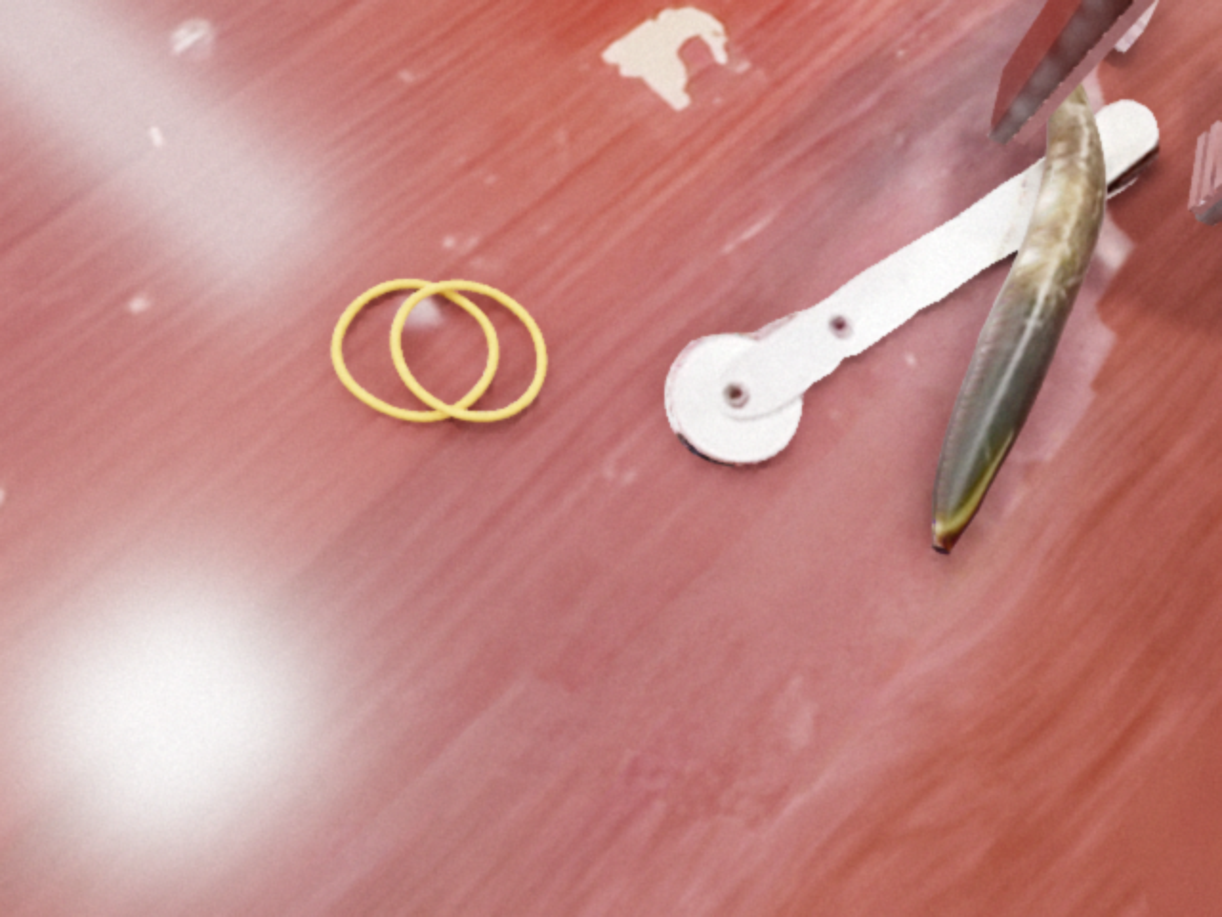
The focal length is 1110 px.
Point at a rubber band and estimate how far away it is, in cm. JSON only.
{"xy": [424, 394], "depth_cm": 22.8}
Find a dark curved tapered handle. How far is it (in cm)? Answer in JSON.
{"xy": [1026, 329], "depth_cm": 24.7}
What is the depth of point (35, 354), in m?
0.22
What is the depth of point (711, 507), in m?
0.24
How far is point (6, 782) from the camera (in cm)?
19.9
